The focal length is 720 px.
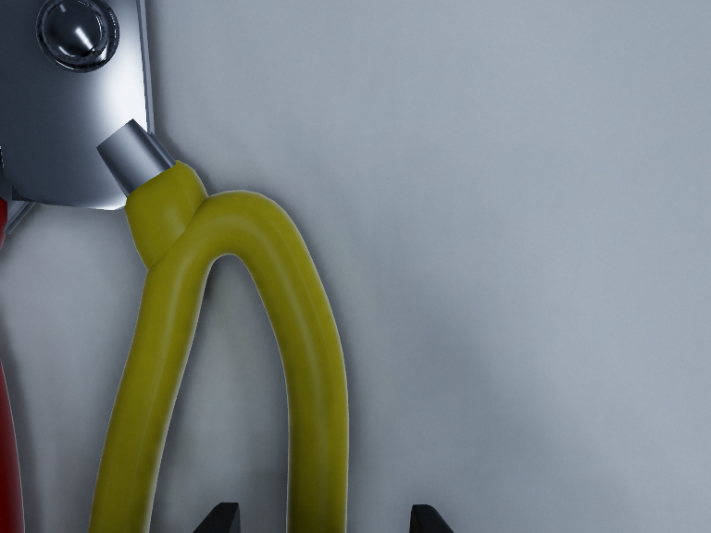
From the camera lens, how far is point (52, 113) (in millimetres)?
102

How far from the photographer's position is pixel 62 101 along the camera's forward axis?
4.01 inches

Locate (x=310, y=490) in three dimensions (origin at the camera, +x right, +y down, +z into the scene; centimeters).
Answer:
(-0.7, 3.4, 10.8)

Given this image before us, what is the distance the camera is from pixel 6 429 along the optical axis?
0.365 ft

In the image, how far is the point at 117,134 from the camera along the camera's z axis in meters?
0.10

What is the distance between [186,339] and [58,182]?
2.9 cm

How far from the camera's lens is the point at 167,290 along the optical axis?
0.10 metres

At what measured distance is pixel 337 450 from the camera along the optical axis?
0.11 meters

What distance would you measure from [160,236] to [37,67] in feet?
0.10

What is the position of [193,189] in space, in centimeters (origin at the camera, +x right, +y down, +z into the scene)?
(-2.3, -1.1, 10.4)

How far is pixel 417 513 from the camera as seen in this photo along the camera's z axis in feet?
0.33

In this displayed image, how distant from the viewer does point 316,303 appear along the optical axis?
4.15 inches
